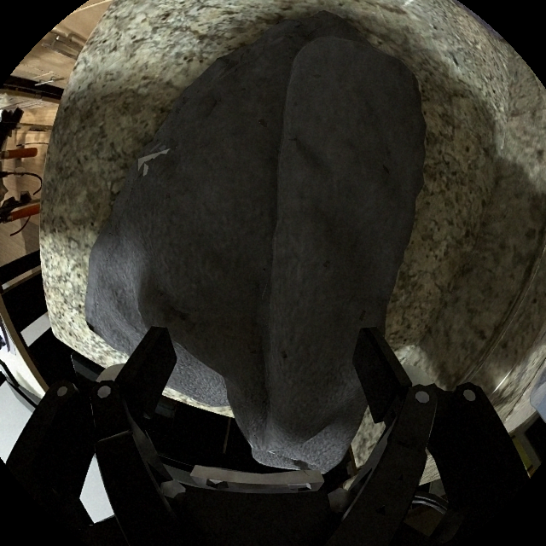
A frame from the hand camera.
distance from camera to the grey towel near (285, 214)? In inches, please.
About 4.2 in from the camera.
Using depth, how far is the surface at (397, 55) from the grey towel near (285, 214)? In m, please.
Close to 0.190 m.
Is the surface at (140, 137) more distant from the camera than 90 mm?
yes
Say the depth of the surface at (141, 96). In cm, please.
Around 12.7 cm.
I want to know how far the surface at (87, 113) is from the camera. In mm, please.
Approximately 125 mm.
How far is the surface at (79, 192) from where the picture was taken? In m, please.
I'd say 0.155 m.
